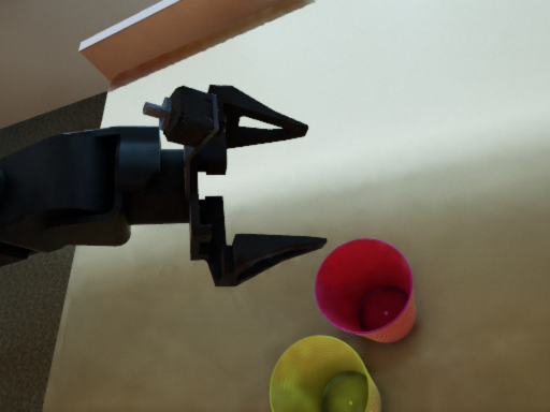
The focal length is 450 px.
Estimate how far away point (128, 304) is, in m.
0.55
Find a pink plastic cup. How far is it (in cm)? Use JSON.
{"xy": [378, 287], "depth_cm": 42.5}
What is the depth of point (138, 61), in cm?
81.1
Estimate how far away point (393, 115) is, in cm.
51.2
